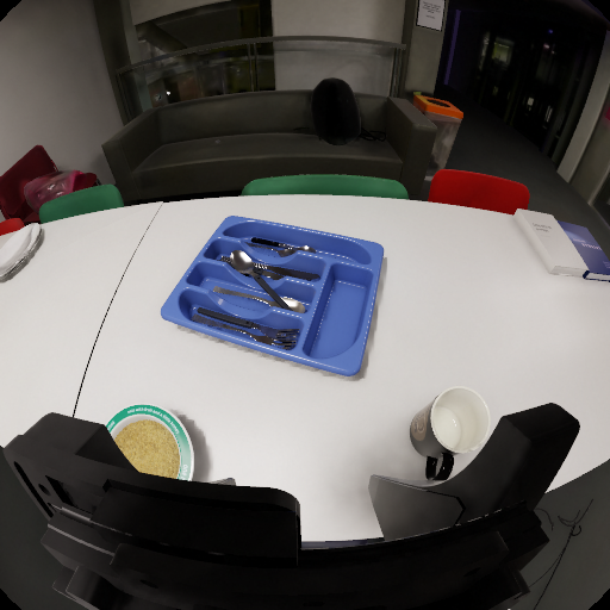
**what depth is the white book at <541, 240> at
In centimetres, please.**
60.0cm.

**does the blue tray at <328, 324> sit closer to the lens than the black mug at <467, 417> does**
Nope.

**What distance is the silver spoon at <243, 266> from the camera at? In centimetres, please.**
55.3cm.

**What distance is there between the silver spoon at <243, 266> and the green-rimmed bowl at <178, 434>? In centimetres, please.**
33.6cm.

